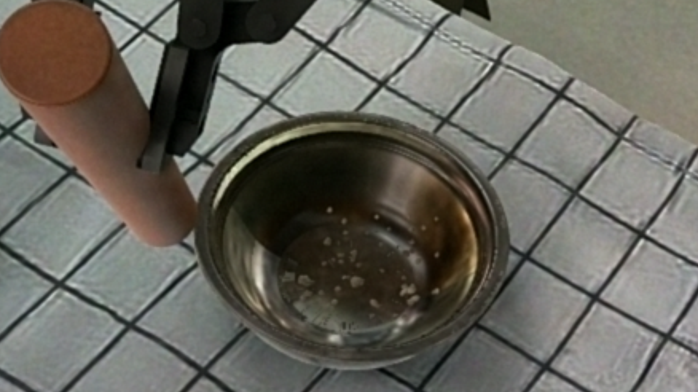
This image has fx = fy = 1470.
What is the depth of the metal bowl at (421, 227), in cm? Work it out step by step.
True span ≈ 13.3 cm
Edges: (193, 240), (509, 240)
Span in the image = 509 - 193 = 316 px
Depth = focal length × true span / span in the image = 1470 × 13.3 / 316 = 61.9 cm
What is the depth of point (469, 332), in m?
0.658
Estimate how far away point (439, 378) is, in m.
0.636
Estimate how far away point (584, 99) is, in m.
0.759
